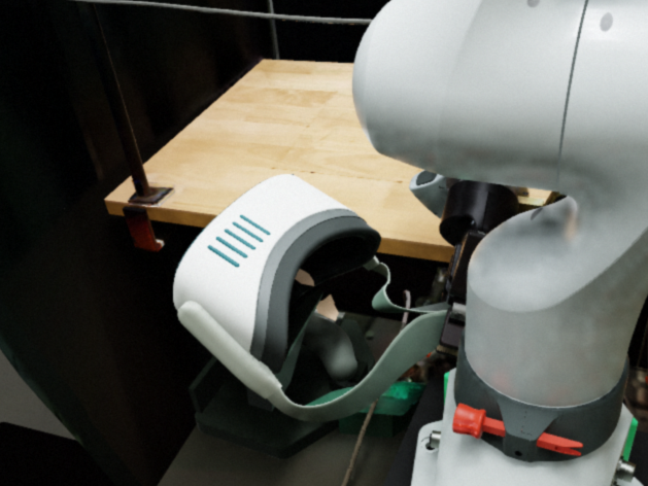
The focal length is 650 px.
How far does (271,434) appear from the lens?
2.150ft

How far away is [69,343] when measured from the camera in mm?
953

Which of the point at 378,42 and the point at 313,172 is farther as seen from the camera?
the point at 313,172

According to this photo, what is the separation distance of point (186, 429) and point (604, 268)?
3.976ft

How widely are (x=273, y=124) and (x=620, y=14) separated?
3.030ft

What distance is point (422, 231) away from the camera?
874mm

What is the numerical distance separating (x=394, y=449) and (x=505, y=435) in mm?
242

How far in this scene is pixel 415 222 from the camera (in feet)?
2.92

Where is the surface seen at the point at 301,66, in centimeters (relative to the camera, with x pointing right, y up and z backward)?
(-4.9, 38.4, -141.3)

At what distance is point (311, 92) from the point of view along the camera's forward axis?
1294mm

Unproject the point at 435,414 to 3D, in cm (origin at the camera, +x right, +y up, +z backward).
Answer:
(10.3, -15.9, -60.0)

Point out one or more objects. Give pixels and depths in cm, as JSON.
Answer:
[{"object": "hand controller", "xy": [316, 339], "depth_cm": 69.8}, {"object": "headset", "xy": [252, 258], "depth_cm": 54.8}]

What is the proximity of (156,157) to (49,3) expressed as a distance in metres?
0.30

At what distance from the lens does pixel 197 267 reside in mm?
540

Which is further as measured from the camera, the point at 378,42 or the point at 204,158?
the point at 204,158

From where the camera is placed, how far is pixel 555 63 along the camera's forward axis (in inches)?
12.13

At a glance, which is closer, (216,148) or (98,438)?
(98,438)

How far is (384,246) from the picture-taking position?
0.88 meters
